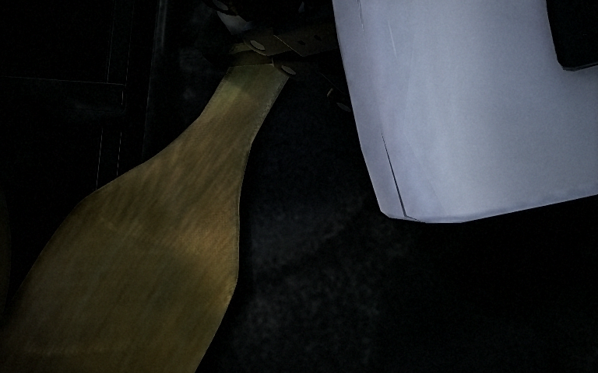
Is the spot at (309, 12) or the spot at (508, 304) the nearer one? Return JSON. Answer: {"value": "spot at (309, 12)"}
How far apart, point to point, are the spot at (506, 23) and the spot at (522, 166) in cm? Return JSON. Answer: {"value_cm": 2.3}
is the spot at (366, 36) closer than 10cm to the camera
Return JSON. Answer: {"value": false}
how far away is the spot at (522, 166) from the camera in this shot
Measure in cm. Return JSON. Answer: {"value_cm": 20.6}
